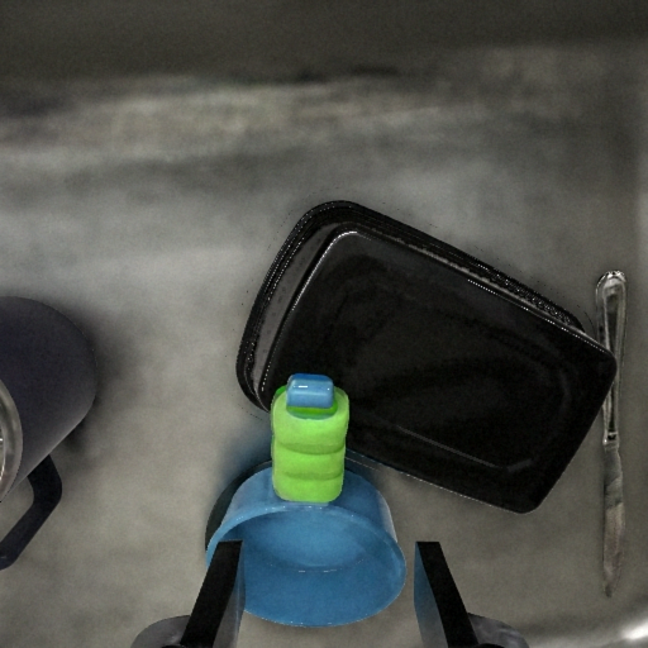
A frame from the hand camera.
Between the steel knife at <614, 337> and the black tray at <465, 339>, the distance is 128 millimeters.
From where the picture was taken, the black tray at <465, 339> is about 236 millimeters away.
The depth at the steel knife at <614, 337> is 293 millimeters.
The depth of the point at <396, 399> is 239 millimeters.
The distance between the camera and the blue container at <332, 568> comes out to 310 millimeters.
